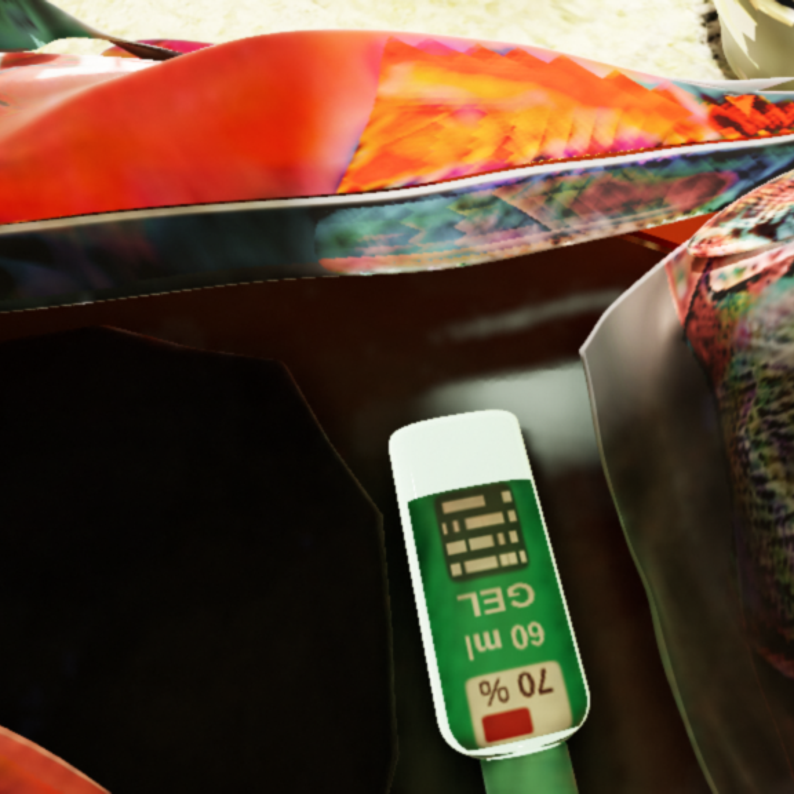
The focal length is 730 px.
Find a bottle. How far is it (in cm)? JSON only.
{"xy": [505, 619], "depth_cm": 18.4}
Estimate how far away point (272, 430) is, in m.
0.189
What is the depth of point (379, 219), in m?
0.159
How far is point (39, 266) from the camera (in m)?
0.139
